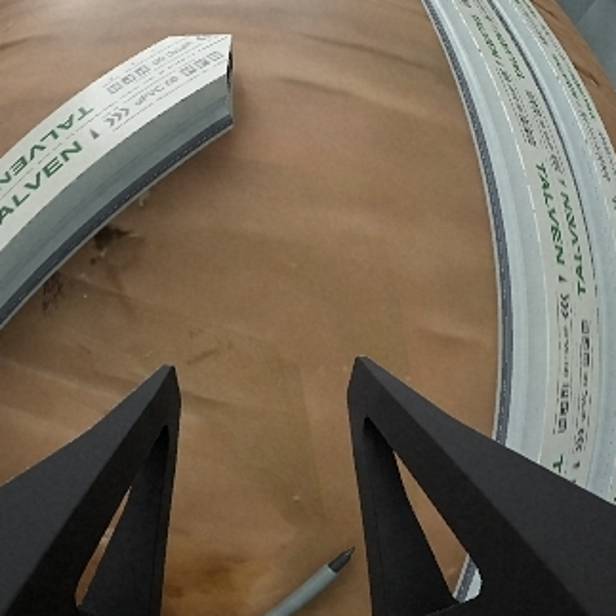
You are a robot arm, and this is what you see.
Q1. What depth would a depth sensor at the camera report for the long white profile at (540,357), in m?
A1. 0.215 meters

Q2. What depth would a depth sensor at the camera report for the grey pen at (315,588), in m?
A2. 0.177 meters

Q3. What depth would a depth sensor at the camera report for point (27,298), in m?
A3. 0.185 meters

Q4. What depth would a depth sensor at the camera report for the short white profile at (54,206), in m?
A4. 0.172 meters

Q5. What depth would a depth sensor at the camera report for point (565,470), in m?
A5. 0.197 meters

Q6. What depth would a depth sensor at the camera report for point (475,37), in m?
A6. 0.271 meters

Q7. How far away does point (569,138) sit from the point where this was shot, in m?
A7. 0.299 meters

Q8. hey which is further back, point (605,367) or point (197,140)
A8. Point (605,367)

